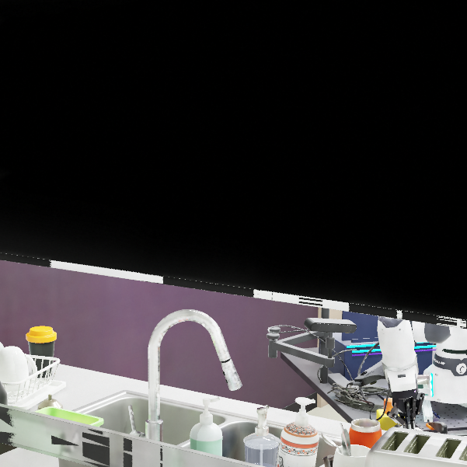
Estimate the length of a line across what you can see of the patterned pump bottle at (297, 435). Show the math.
True size: about 8.7 cm
Edges: (281, 433), (319, 439)
Size in pixels = sqrt((319 - 281)^2 + (439 - 433)^2) = 38 px
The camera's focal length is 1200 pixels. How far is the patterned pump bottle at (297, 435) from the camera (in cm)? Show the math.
Distance = focal length * true size / size in pixels = 1200 * 8.7 / 38 = 274.7 cm
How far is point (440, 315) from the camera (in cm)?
240.5
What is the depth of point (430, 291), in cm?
240.9
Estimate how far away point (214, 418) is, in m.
3.423
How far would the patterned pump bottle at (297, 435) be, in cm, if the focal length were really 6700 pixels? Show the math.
Distance = focal length * true size / size in pixels = 6700 * 8.7 / 38 = 1533.9 cm
